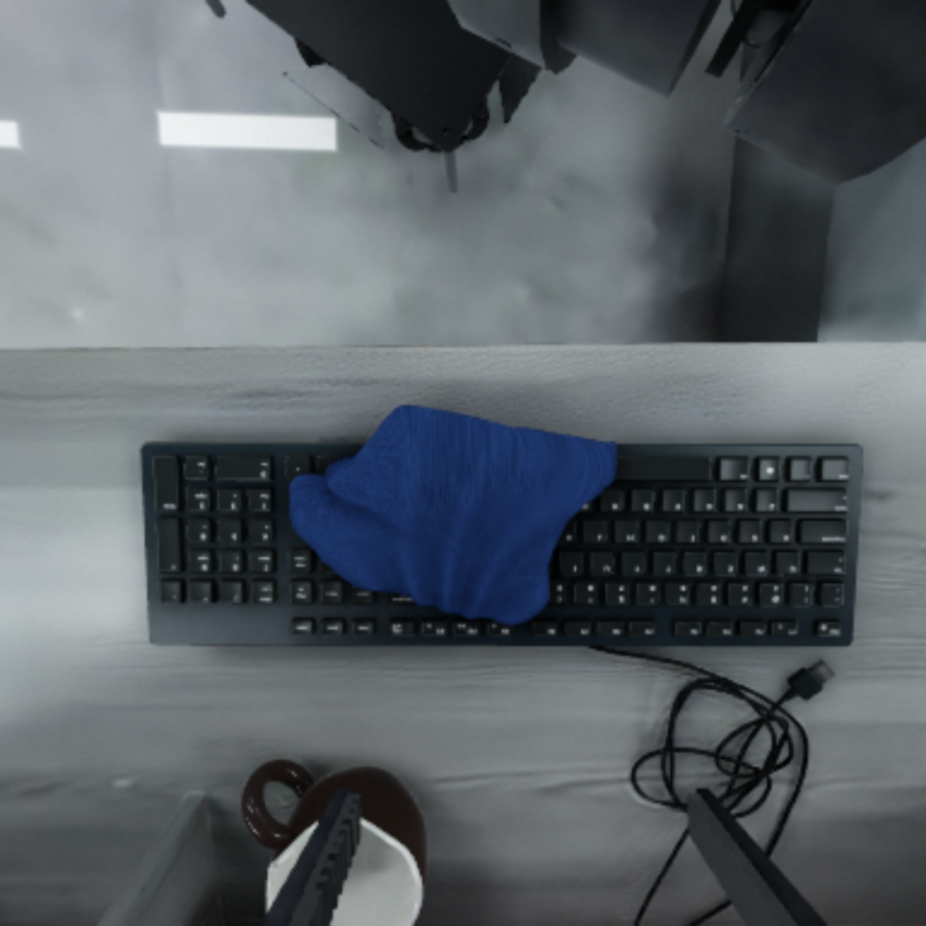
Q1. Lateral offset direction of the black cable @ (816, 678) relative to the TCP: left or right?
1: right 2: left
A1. 1

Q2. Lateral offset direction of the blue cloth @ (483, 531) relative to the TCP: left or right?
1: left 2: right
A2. 1

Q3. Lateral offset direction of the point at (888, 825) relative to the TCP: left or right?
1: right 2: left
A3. 1

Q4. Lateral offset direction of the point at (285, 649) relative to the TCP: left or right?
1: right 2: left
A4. 2

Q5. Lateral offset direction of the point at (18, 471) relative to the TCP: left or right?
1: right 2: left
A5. 2

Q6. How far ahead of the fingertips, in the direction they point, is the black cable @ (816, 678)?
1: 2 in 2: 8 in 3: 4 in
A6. 2

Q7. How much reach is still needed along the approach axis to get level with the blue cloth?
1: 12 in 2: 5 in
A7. 2

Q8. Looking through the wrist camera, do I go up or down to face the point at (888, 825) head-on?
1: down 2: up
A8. 1

